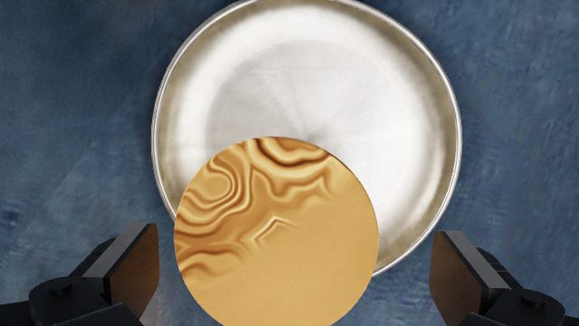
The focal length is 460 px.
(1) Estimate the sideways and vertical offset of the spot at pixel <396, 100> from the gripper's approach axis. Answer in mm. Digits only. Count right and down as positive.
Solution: (+46, -39)
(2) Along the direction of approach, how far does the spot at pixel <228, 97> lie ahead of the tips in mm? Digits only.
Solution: 72
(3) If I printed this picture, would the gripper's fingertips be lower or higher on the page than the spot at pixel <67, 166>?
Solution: lower
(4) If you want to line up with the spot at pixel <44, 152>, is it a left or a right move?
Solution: left
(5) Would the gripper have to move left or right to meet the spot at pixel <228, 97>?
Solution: left
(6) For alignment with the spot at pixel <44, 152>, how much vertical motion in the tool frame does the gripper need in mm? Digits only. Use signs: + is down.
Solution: -14
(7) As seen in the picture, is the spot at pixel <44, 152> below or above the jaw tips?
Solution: above
